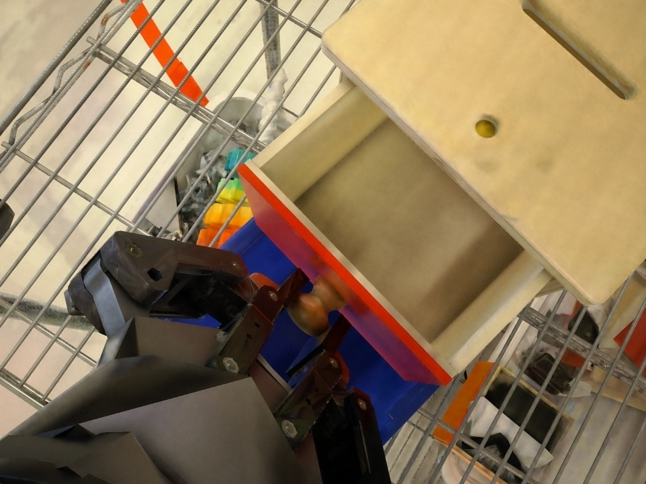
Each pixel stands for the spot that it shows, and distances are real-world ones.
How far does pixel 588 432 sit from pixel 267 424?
0.858m

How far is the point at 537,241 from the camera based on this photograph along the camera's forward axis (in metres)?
0.212

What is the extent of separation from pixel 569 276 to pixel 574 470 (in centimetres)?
75.5

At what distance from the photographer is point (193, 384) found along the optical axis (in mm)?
128

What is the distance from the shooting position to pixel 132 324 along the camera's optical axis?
16.1 cm

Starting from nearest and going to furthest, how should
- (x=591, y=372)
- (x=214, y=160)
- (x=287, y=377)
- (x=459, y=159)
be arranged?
(x=459, y=159) < (x=287, y=377) < (x=214, y=160) < (x=591, y=372)

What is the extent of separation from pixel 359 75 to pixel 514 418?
2.230ft

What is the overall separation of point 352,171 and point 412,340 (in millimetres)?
130

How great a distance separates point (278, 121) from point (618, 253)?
2.652 feet

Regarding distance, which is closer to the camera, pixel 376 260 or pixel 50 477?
pixel 50 477

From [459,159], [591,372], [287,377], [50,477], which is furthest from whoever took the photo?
[591,372]

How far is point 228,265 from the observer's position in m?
0.212

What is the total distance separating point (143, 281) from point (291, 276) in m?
0.090

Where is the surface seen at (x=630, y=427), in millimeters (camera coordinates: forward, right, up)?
(852, 460, -277)

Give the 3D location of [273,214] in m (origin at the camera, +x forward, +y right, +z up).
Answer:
(0.235, -0.021, 0.011)

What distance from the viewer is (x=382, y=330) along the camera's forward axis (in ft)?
0.760

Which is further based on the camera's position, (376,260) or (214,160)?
(214,160)

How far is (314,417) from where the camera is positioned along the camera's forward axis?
0.181 meters

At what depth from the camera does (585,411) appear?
85.4 centimetres

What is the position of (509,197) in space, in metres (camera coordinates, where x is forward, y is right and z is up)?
(0.215, 0.071, 0.017)

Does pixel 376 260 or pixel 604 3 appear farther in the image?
pixel 376 260

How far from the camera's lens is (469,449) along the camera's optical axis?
2.496 ft

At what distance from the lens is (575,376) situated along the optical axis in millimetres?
839
